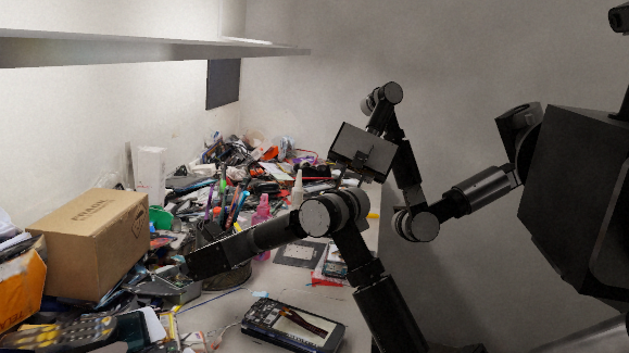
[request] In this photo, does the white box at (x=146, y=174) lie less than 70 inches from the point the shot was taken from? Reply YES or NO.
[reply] YES
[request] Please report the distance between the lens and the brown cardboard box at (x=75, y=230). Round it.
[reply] Depth: 24 inches.
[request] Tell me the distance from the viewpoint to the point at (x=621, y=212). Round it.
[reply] 22 inches, roughly.
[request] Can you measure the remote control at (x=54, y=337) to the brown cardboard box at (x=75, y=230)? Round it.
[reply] Roughly 6 inches in a straight line.
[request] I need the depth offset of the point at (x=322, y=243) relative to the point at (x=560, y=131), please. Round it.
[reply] 10 inches more distance.
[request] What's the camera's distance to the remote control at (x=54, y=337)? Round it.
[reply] Maybe 22 inches.
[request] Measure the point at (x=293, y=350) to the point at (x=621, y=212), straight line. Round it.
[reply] Straight line: 20 inches.
